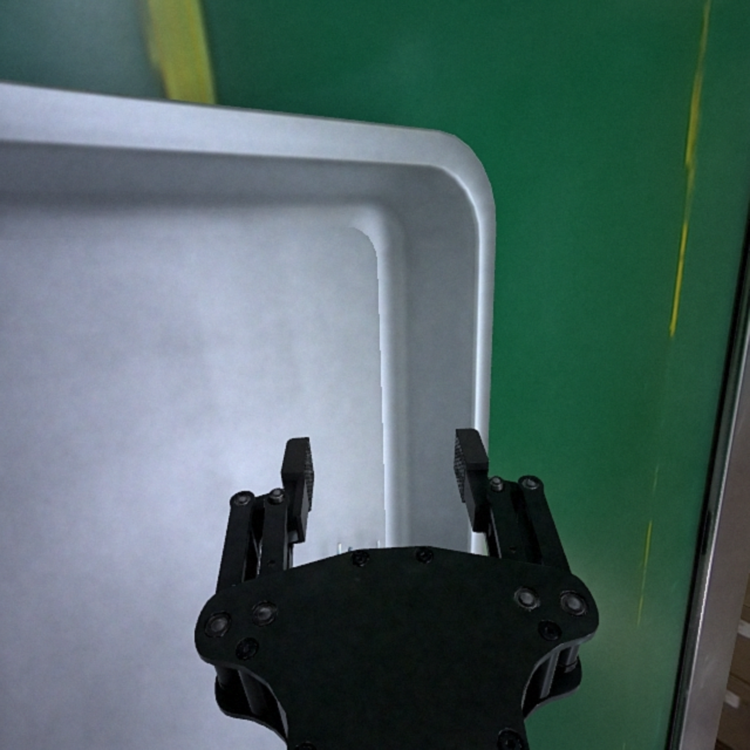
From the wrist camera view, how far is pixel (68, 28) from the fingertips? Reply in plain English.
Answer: Right now, pixel (68, 28) is 0.168m from the gripper tips.
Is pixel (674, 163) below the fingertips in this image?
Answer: No.
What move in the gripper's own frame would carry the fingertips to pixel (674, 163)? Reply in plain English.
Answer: From the current fingertip position, pixel (674, 163) is reached by moving 0.268m to the right, 0.055m up and 0.317m forward.
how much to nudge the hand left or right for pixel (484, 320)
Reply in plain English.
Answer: With respect to the gripper tips, the lateral displacement of pixel (484, 320) is 0.051m to the right.
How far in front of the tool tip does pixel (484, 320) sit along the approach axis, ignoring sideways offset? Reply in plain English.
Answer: Ignoring sideways offset, pixel (484, 320) is ahead of the fingertips along the gripper's axis by 0.076m.
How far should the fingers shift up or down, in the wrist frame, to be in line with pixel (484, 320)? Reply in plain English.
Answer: From the hand camera's perspective, pixel (484, 320) is offset from the gripper centerline by 0.019m up.
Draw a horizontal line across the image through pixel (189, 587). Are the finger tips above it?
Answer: Yes.
